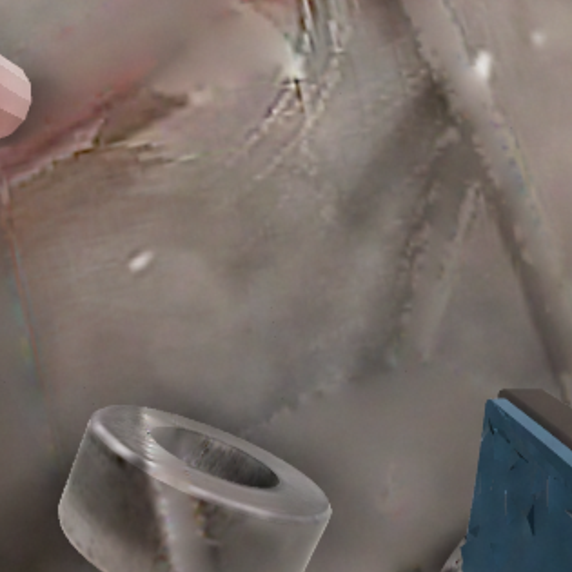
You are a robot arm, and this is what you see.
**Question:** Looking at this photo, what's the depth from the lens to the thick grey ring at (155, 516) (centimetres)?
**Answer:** Roughly 8.8cm.

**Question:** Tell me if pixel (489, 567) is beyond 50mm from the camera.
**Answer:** Yes.

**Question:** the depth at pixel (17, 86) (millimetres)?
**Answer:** Roughly 116mm.

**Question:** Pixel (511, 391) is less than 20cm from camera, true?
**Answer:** Yes.

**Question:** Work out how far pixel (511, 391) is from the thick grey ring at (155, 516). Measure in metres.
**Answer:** Roughly 0.050m.

